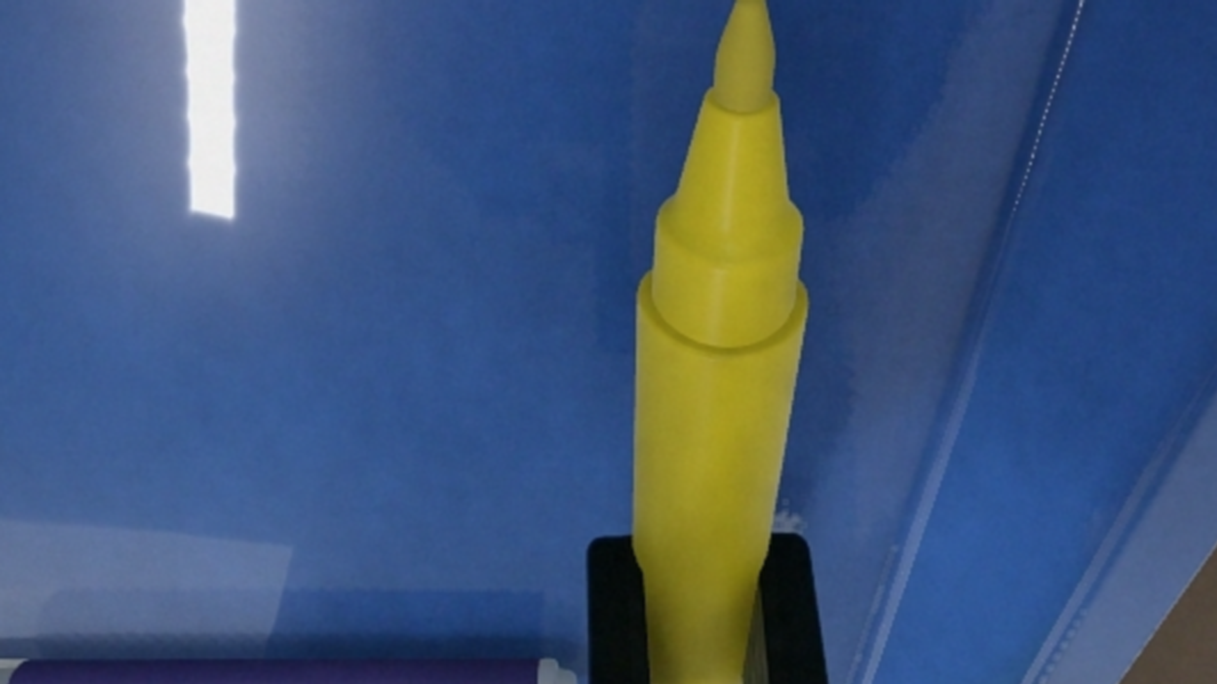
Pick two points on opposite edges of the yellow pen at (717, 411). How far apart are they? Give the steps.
Actual size ~ 1.5 cm
Endpoints: (636, 410), (791, 413)
Size in the image = sqrt((791 - 636)**2 + (413 - 410)**2) = 155 px
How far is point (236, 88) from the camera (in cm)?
10.9
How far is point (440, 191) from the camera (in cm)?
11.8
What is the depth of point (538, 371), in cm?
13.8
